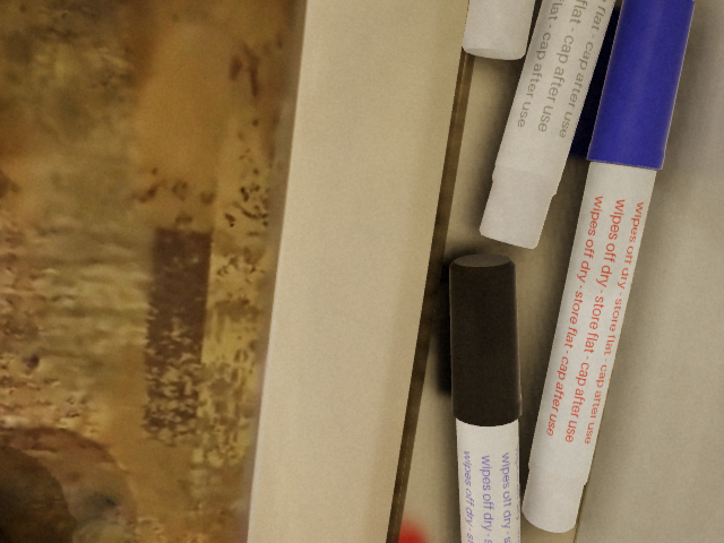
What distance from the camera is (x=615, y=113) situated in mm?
158

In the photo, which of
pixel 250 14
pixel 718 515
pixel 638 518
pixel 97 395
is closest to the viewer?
pixel 718 515

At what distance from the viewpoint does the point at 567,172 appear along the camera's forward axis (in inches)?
6.78

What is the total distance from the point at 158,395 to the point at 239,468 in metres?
0.176

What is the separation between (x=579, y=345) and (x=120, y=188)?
2.797ft

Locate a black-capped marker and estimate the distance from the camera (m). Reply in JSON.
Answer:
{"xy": [490, 487], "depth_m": 0.168}

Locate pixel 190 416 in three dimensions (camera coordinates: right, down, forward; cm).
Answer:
(-26.0, 22.0, 101.1)

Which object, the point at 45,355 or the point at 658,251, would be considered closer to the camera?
the point at 658,251

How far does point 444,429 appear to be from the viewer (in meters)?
0.180

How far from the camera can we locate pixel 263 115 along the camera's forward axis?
941 mm

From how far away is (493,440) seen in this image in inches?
6.48

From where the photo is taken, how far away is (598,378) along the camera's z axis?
0.552 feet

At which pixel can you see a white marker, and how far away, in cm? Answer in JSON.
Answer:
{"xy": [561, 25], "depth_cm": 14.8}

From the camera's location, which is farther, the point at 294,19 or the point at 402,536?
the point at 294,19

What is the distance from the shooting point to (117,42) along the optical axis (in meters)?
0.875

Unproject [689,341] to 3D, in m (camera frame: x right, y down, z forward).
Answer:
(0.080, 0.017, 0.162)

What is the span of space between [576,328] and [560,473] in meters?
0.038

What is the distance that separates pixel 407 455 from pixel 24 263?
87.1 cm

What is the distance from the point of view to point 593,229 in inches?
6.43
